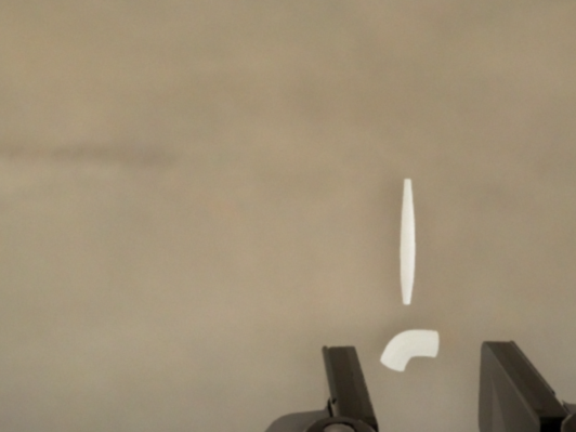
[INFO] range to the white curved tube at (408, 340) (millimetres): 173
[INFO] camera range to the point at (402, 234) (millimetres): 171
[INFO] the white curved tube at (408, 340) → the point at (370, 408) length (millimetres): 44
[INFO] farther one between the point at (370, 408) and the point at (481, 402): point at (481, 402)
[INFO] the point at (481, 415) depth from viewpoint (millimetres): 163
